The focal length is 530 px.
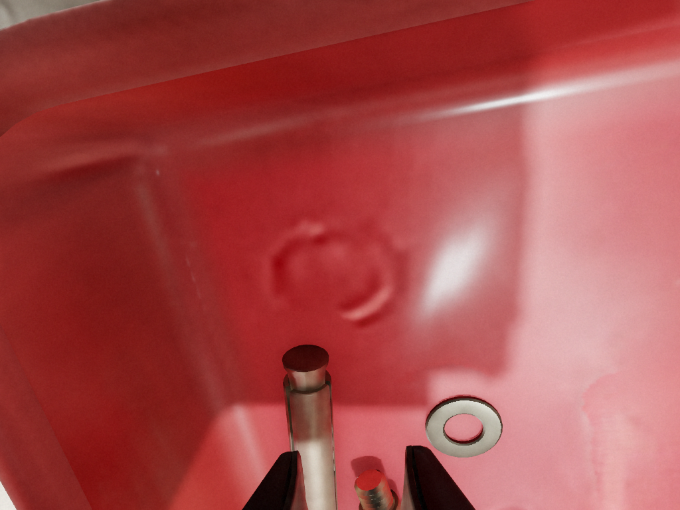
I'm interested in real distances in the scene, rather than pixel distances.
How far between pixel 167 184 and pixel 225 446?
2.41 inches

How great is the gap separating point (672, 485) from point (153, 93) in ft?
0.437

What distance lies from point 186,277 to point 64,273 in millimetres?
27

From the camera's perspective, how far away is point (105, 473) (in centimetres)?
8.9

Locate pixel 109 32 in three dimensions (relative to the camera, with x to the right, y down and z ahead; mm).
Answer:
(-22, -21, 51)

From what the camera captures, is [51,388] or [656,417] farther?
[656,417]

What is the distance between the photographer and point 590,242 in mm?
98

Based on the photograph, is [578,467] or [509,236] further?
[578,467]

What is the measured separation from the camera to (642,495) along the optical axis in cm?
12.2

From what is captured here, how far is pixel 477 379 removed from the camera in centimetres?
11.2

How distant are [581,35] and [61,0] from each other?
0.185 meters

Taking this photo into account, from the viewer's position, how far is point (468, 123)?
0.091 meters

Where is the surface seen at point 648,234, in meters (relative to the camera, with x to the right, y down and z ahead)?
(0.056, -0.004, 0.096)

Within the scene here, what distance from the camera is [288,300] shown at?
108 millimetres

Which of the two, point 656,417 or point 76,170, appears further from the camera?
point 656,417

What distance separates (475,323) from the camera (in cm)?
10.7

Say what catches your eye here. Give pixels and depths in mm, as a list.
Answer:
- metal washer (432, 429): 117 mm

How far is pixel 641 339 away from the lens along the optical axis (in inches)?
4.14
